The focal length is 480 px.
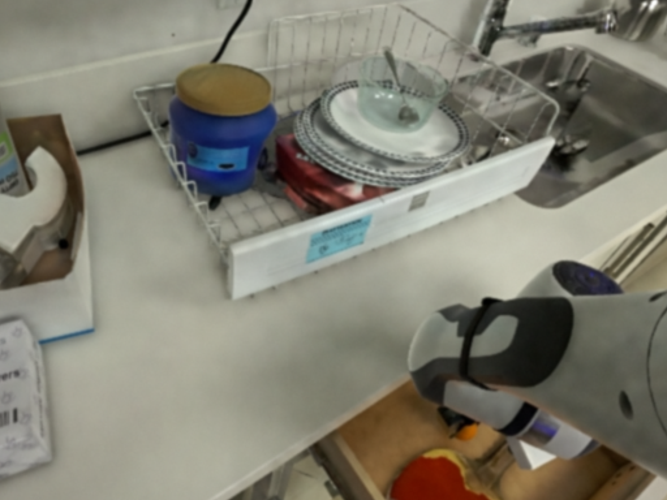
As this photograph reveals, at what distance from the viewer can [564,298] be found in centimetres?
31.2

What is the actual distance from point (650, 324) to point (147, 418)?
491 mm

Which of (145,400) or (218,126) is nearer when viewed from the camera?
(145,400)

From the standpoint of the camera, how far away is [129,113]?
0.822 metres

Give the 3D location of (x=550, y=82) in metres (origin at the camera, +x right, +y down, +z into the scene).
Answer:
(0.640, -0.503, 1.496)

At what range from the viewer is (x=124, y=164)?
31.76 inches

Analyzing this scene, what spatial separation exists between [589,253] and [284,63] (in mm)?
657

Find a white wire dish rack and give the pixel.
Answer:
(267, 251)

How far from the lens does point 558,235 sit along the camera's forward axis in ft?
2.818

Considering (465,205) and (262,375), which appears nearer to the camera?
(262,375)

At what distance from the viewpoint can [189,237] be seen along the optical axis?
72.4 cm

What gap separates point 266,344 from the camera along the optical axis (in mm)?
628

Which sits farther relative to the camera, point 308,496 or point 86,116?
point 308,496

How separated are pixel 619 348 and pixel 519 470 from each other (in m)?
0.571

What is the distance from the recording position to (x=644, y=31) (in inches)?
56.70

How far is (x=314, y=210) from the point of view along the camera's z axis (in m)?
0.780

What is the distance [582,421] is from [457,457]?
0.496m

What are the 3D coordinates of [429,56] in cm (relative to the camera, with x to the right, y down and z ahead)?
(23.7, -49.2, 123.7)
